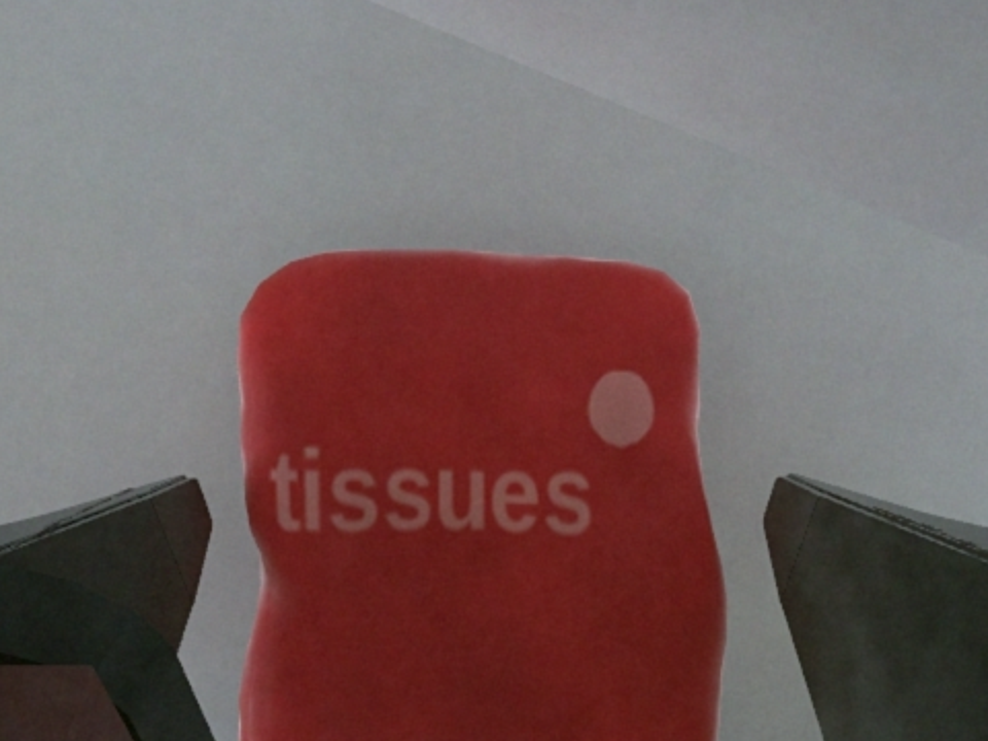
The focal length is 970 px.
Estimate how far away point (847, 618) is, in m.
0.118
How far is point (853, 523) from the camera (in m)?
0.115
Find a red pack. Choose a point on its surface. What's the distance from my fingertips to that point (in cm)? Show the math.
Where the fingertips would meet: pixel (484, 466), depth ≈ 14.4 cm
Red pack: pixel (550, 455), depth ≈ 13.8 cm
Forward = object depth - fingertip depth = 13.8 - 14.4 = -0.6 cm
Right of the fingertips ≈ 0.9 cm
Down from the fingertips ≈ -0.2 cm
Distance = √(forward² + right² + down²) = √((-0.6)² + 0.9² + (-0.2)²) = 1.1 cm
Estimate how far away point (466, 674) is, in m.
0.137
